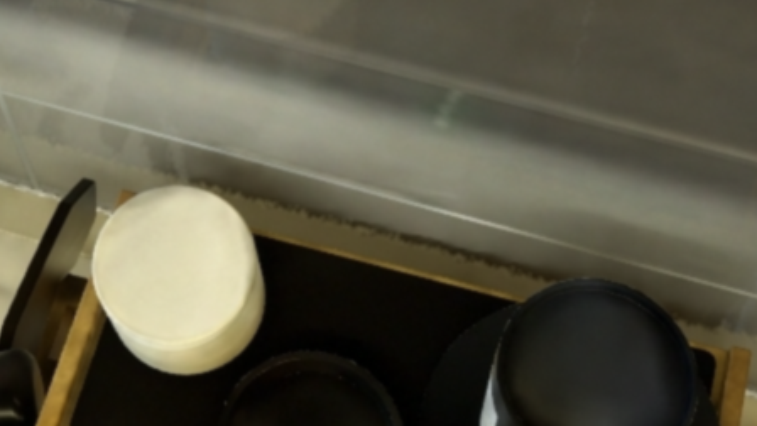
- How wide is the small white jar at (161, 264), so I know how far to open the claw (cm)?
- roughly 6.0 cm
